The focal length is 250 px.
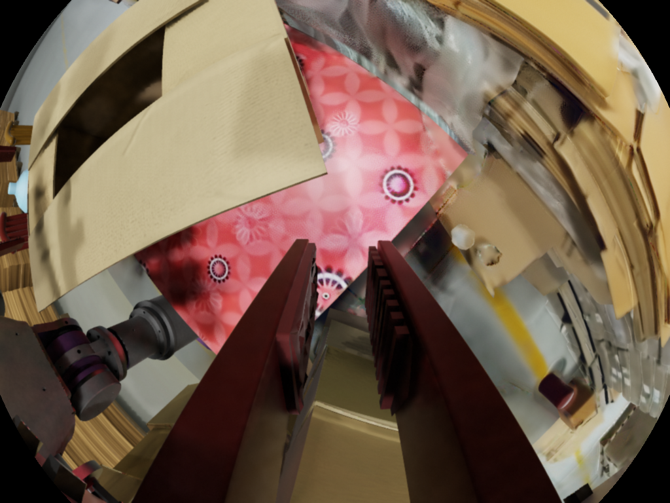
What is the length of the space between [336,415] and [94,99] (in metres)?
0.808

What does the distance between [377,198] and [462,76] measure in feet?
0.792

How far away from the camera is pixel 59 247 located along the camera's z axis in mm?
167

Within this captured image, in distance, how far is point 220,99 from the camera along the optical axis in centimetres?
14.4

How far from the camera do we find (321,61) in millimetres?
385

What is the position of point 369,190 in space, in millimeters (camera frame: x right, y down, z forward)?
(56, -99, 399)

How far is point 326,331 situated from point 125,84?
987 millimetres

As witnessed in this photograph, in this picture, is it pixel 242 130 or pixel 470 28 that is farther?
pixel 470 28

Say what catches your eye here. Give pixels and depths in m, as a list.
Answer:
- dark red cylinder (548, 385): 1.049 m
- plain brown cardboard box (186, 123): 0.147 m

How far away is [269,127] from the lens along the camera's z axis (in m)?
0.141

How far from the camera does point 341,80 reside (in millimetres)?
386

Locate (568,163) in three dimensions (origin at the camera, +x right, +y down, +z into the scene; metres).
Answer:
(0.327, -0.123, 0.227)

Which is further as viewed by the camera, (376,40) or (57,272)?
(376,40)

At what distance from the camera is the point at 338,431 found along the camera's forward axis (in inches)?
15.21

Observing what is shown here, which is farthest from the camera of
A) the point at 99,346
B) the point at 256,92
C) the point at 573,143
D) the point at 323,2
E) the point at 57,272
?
the point at 99,346

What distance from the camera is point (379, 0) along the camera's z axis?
0.220 m

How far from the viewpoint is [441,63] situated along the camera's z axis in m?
0.283

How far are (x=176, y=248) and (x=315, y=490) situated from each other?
48.9 centimetres
